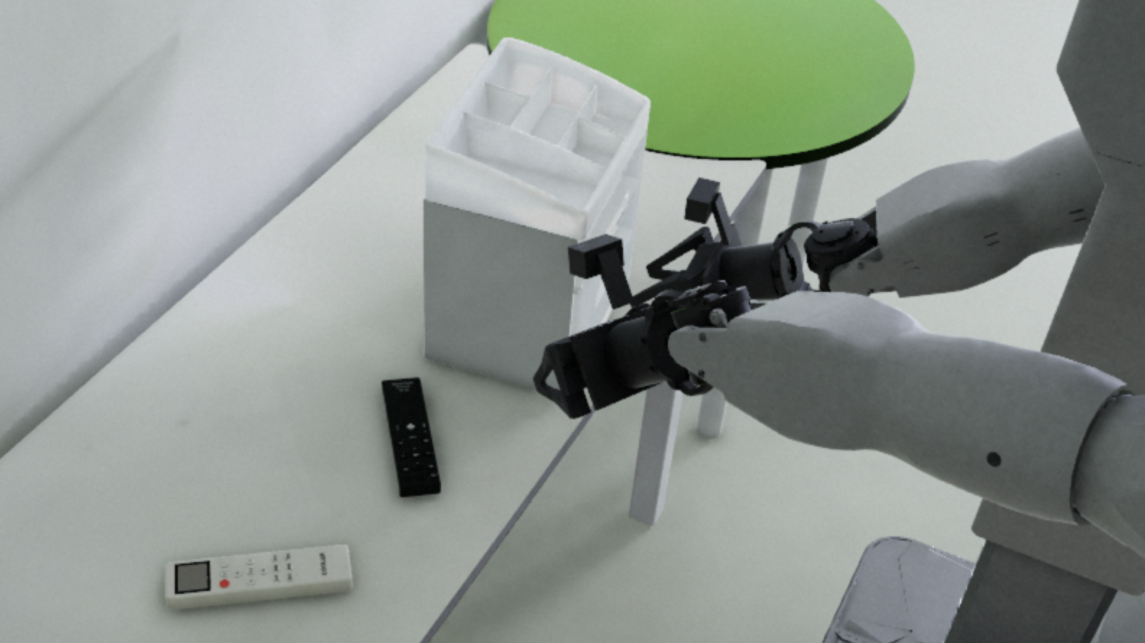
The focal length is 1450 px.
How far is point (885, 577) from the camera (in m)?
1.77
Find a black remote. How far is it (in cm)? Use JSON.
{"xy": [414, 447], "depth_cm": 141.7}
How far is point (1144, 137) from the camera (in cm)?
101.3
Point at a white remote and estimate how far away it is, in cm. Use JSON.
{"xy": [239, 578], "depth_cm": 128.6}
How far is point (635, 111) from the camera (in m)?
1.50
